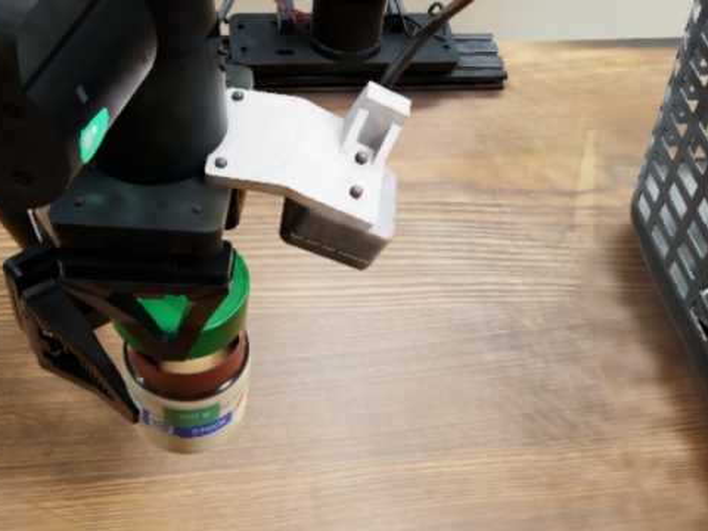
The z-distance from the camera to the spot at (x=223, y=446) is 0.612 m.
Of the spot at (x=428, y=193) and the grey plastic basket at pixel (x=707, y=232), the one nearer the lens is the grey plastic basket at pixel (x=707, y=232).
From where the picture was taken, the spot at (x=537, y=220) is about 0.772 m away.
